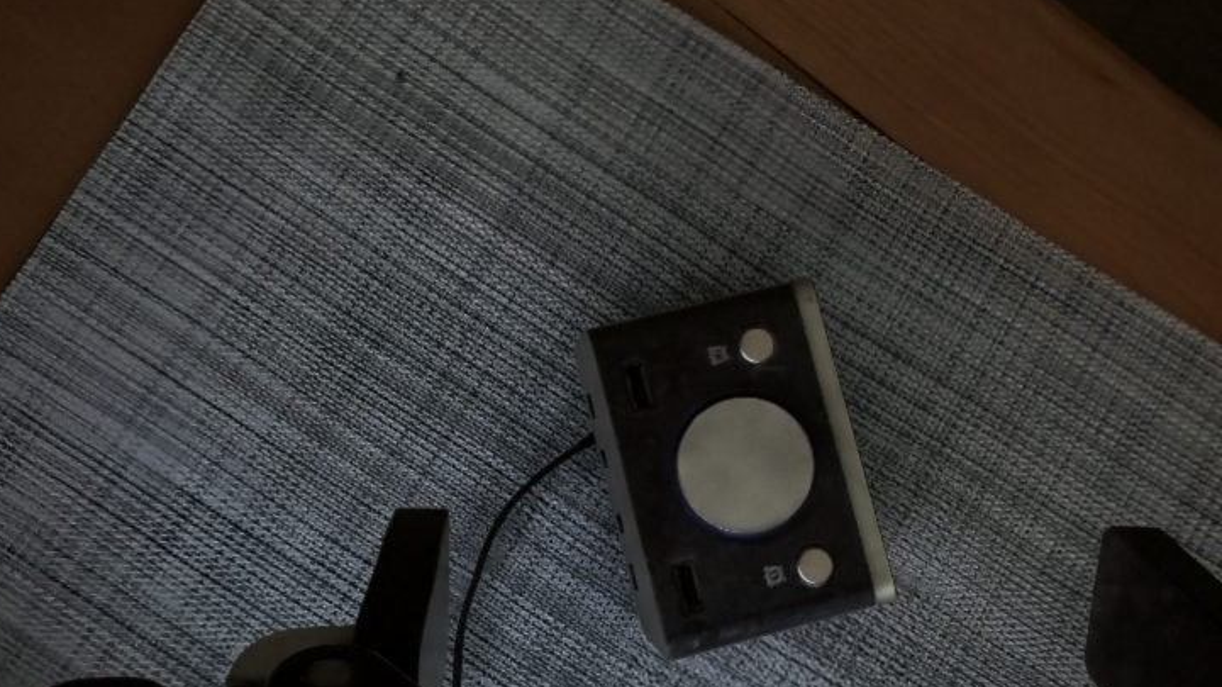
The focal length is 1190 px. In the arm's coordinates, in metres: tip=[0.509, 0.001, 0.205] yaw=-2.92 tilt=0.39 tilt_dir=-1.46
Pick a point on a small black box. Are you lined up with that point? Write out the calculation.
Small black box: at (712, 560)
Going straight down, the gripper lands at: (605, 495)
Offset right in the picture ≈ 0.025 m
Offset up in the picture ≈ -0.016 m
Picture right, in the arm's axes = (cos(yaw), sin(yaw)) = (cos(-2.92), sin(-2.92)) = (-0.976, -0.220)
Picture up, in the arm's axes = (-sin(yaw), cos(yaw)) = (0.220, -0.976)
Move = offset right * picture right + offset up * picture up = 0.025 * (-0.976, -0.220) + (-0.016) * (0.220, -0.976) = (-0.028, 0.010) m
Goal = tip + move = (0.509, 0.001) + (-0.028, 0.010) = (0.481, 0.011) m
Length of the move = sqrt((-0.028)^2 + 0.010^2) = 0.030 m
Lined up (within 0.02 m)? 0.030 >= 0.02, so no
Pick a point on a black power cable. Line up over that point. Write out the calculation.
Black power cable: at (468, 601)
Going straight down, the gripper lands at: (605, 495)
Offset right in the picture ≈ -0.045 m
Offset up in the picture ≈ -0.035 m
Picture right, in the arm's axes = (cos(yaw), sin(yaw)) = (cos(-2.92), sin(-2.92)) = (-0.976, -0.220)
Picture up, in the arm's axes = (-sin(yaw), cos(yaw)) = (0.220, -0.976)
Move = offset right * picture right + offset up * picture up = -0.045 * (-0.976, -0.220) + (-0.035) * (0.220, -0.976) = (0.036, 0.044) m
Goal = tip + move = (0.509, 0.001) + (0.036, 0.044) = (0.545, 0.045) m
Length of the move = sqrt(0.036^2 + 0.044^2) = 0.057 m
Lined up before the move (within 0.02 m)? 0.057 >= 0.02, so no
